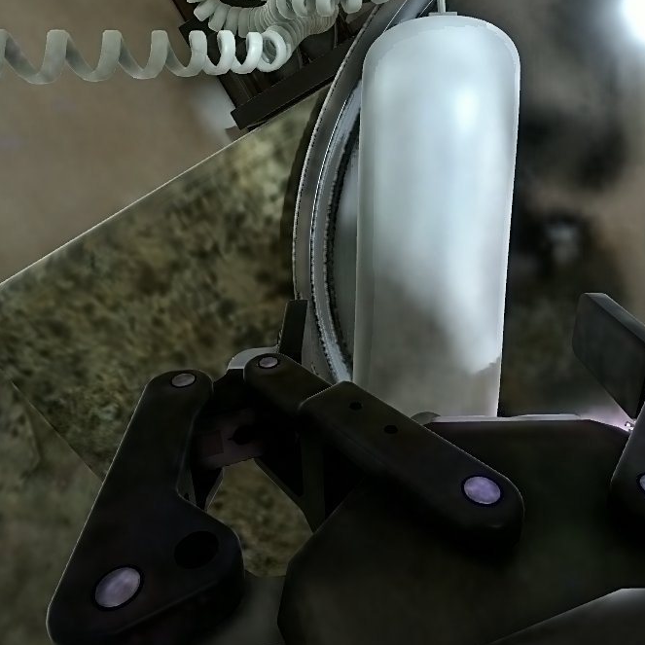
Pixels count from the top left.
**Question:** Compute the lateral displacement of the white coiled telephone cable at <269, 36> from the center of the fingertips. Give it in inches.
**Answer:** Best guess: 2.3 in to the left.

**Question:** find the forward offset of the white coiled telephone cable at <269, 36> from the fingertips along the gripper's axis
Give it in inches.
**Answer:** Still 1.5 in.

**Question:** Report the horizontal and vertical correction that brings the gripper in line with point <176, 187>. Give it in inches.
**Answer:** Needs 4.1 in to the left and 1.3 in up to point at point <176, 187>.

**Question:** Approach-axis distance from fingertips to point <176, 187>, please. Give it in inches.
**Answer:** 2.0 in or so.

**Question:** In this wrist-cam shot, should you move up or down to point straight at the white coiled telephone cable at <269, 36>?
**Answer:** Go up.

